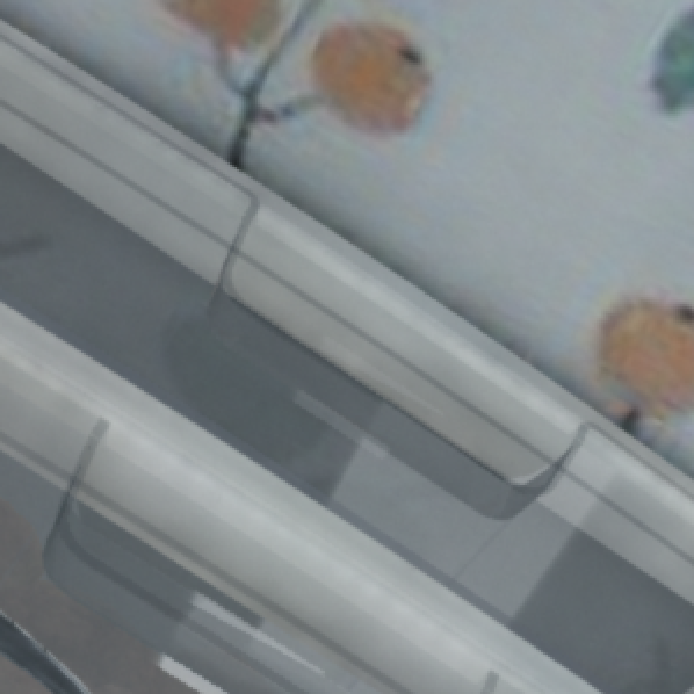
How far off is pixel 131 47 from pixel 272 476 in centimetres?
8.5

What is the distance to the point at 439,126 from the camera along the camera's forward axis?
11.44 inches

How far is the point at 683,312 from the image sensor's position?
29.6cm

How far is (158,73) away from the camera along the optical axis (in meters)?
0.302

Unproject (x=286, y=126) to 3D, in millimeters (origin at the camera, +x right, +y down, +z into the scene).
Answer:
(-10, -38, 300)

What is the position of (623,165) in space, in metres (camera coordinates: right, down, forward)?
(0.045, -0.030, 0.284)

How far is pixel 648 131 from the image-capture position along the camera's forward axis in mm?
279

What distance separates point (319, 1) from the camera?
0.284 m

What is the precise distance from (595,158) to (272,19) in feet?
0.191

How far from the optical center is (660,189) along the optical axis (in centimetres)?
28.4

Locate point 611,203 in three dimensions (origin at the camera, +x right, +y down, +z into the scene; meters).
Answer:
(0.044, -0.024, 0.288)

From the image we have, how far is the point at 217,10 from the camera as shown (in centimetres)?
29.1

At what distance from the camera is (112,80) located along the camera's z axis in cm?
30.6

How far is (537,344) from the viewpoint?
309 mm
